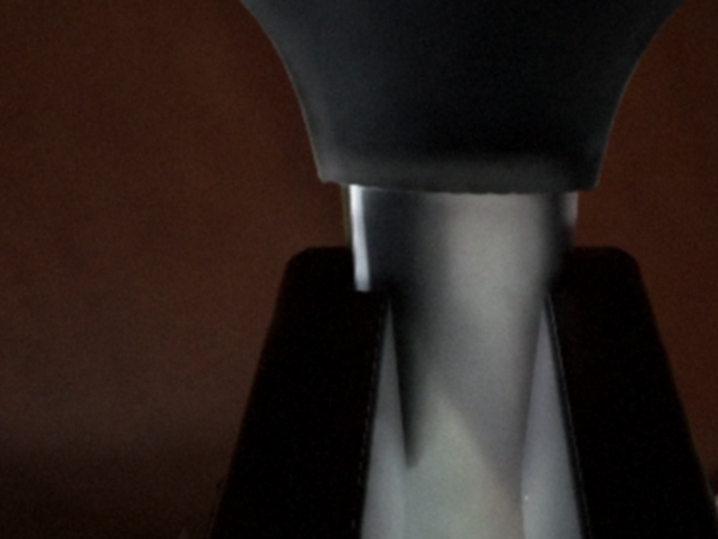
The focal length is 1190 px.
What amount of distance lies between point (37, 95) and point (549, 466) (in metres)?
0.13

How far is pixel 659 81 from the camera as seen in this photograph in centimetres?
16.2

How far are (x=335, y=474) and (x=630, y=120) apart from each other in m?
0.12

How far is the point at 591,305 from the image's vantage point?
66 millimetres

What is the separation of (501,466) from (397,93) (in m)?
0.04

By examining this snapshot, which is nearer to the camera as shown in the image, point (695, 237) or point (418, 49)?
point (418, 49)

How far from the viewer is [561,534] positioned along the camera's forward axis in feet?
0.19

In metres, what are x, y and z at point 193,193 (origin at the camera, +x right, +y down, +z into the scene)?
(-0.024, -0.011, 0.178)

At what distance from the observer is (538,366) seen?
0.234 ft

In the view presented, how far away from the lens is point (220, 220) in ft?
0.59

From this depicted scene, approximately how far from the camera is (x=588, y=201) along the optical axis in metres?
0.17

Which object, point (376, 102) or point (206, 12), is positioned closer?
point (376, 102)

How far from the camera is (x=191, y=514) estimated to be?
0.21 meters

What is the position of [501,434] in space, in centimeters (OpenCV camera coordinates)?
(1.0, 1.1, 8.0)

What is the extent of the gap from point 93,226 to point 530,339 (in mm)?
122

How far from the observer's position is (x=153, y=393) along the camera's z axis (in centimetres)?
19.7

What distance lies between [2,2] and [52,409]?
0.07 m

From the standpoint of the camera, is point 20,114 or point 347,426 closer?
point 347,426

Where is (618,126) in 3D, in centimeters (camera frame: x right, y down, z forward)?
(3.7, -2.0, 16.6)

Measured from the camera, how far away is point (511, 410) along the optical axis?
78mm
